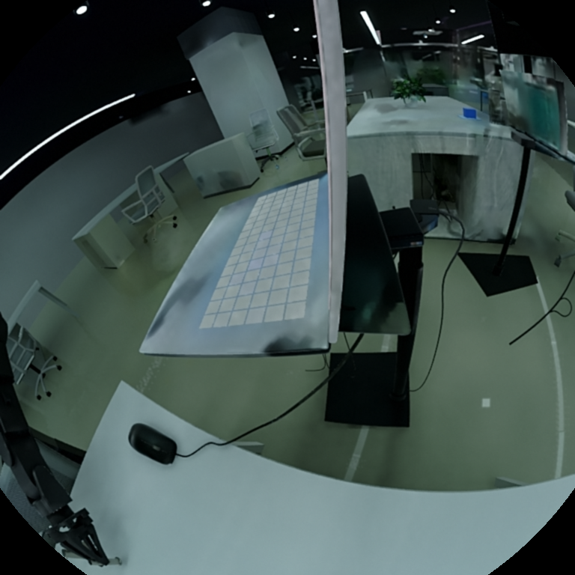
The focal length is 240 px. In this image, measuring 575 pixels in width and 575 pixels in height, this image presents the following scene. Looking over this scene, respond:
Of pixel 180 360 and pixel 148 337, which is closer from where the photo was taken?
pixel 148 337

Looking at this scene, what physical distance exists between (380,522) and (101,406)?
203.2 centimetres

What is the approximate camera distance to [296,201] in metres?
0.333

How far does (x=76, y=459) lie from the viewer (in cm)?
53.3

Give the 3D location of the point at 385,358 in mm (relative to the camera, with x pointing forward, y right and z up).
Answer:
(1028, 458, -329)

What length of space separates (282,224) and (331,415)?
0.912 meters

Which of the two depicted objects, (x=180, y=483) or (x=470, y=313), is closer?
(x=180, y=483)

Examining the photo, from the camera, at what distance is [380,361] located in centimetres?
102.7

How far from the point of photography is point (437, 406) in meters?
0.803

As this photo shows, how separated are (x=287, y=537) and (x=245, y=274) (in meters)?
0.338

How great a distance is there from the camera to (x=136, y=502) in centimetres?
24.0

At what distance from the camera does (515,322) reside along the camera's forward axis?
34.12 inches

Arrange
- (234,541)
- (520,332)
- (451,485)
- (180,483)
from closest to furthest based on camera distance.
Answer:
(234,541)
(180,483)
(451,485)
(520,332)

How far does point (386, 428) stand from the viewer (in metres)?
0.827

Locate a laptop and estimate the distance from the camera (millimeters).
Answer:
(279, 258), 253 millimeters

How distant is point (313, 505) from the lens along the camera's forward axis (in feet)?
0.693

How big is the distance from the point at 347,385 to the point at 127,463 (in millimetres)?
913

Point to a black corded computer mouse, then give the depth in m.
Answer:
[154, 443], 0.292 m

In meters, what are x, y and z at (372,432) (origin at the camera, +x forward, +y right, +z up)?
(0.837, 0.353, -0.602)
